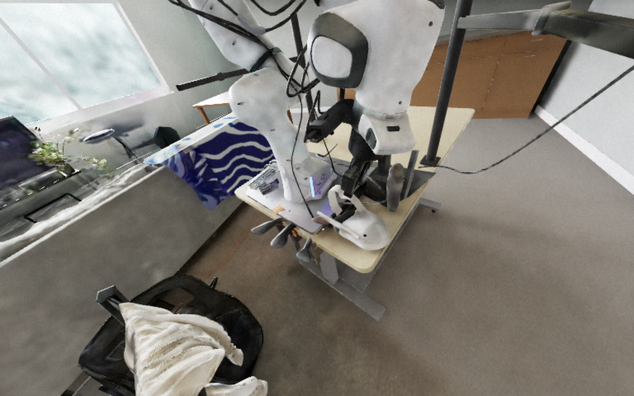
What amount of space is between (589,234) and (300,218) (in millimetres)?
1806

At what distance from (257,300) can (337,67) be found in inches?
52.64

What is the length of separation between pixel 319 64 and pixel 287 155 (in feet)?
0.997

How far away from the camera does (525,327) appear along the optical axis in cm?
91.1

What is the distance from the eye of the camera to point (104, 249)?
94.0cm

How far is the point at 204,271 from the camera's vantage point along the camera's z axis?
1.485 metres

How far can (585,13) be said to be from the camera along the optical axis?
0.236 meters

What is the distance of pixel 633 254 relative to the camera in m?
1.060

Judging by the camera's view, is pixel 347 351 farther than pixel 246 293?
No

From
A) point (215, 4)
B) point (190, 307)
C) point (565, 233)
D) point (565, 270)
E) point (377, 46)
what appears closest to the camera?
point (377, 46)

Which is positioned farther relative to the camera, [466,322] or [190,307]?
[466,322]

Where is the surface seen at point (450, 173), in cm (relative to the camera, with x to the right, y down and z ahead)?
(125.5, -22.9, 183.0)

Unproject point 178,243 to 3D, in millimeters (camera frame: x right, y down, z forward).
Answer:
(-937, 310, 1317)

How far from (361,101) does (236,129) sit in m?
1.461

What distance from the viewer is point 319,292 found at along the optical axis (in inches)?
47.47

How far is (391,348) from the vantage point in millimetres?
940

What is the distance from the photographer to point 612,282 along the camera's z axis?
983mm
